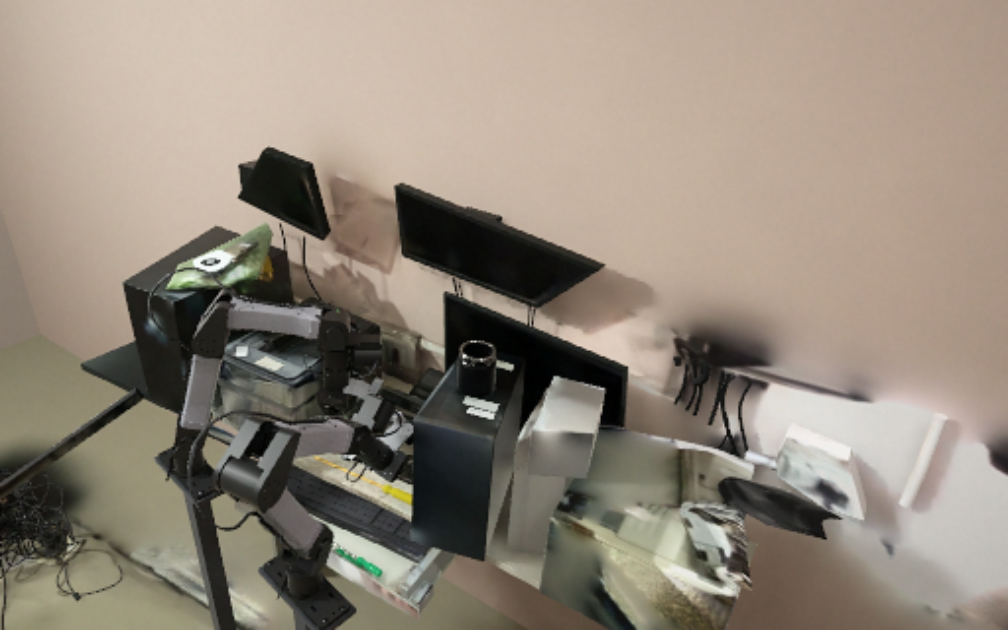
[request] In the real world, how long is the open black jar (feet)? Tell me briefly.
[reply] 0.4ft.
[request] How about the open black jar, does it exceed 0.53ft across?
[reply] No.
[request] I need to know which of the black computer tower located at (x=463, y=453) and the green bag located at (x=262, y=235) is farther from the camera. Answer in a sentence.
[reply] The green bag is further away.
